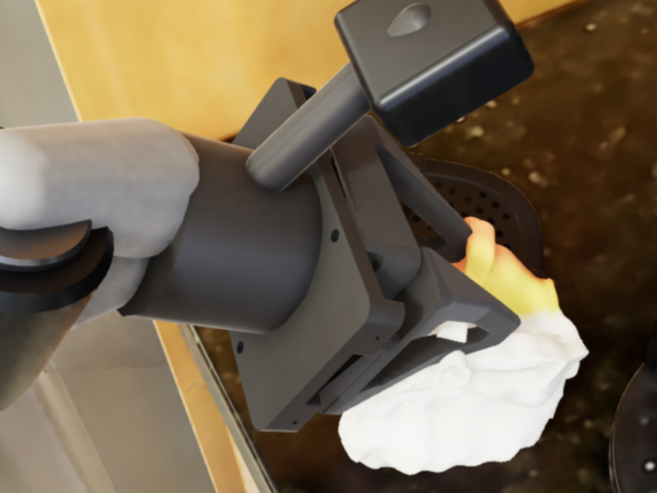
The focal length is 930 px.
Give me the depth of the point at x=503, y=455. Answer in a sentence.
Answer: The distance from the camera to the point at x=503, y=455 is 39.2 cm.
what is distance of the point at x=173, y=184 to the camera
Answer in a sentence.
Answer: The camera sees the point at x=173, y=184 at a depth of 24.6 cm.
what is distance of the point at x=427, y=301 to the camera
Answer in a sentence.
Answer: In this image, the depth of the point at x=427, y=301 is roughly 28.0 cm.
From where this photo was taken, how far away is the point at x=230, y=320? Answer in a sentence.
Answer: The estimated depth of the point at x=230, y=320 from the camera is 27.9 cm.
